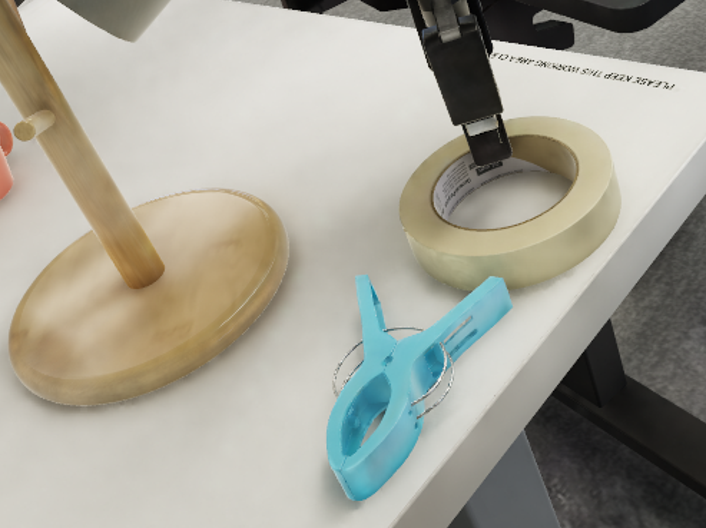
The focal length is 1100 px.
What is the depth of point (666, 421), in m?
1.278
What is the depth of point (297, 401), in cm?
52.7
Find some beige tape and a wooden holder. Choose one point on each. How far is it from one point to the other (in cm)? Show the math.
Beige tape: at (431, 245), depth: about 55.3 cm
Wooden holder: at (138, 319), depth: about 58.9 cm
Gap across the image: about 16.4 cm
Depth gap = 58.9 - 55.3 = 3.6 cm
Straight-line distance = sqrt(gap across the image^2 + depth gap^2) = sqrt(16.4^2 + 3.6^2) = 16.8 cm
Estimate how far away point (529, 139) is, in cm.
60.8
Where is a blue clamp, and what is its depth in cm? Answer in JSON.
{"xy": [390, 368], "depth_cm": 49.6}
